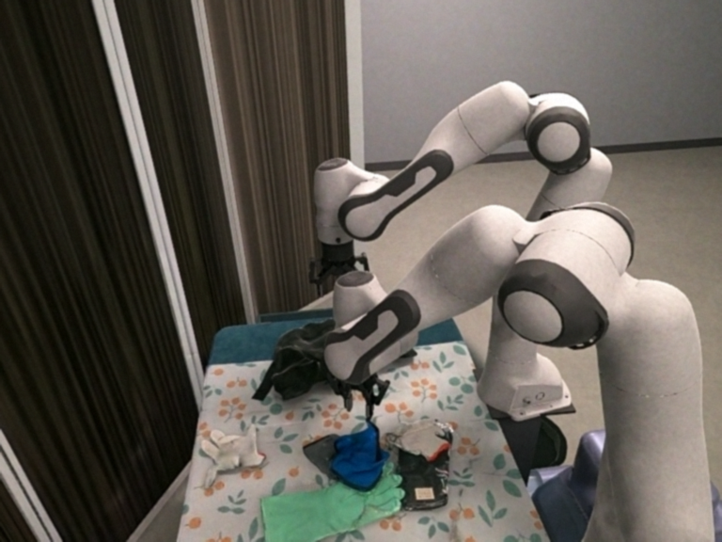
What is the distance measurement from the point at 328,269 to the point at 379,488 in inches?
19.38

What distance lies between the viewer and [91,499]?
1.545m

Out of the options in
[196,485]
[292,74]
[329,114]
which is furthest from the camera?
[329,114]

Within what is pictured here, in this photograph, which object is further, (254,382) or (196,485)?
(254,382)

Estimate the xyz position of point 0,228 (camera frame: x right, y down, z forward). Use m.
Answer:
(-0.781, -0.093, 1.149)

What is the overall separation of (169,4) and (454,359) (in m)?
1.321

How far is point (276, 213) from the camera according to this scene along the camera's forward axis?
7.445 ft

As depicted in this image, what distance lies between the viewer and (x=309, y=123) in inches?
87.25

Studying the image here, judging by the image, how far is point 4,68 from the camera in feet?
3.589

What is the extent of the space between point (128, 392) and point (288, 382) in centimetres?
60.1

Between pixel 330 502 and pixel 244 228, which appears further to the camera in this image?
pixel 244 228

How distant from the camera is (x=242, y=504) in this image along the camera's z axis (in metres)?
1.073

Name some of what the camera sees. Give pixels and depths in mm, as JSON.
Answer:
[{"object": "white glove", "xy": [424, 433], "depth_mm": 1186}, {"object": "green rubber glove", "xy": [332, 510], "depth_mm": 1050}]

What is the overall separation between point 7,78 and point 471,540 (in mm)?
1312

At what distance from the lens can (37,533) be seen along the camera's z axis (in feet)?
4.471

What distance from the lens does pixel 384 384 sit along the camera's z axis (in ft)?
3.559

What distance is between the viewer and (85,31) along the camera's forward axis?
4.086 ft

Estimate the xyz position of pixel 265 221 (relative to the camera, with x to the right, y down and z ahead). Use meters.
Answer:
(-0.404, -0.209, 2.244)
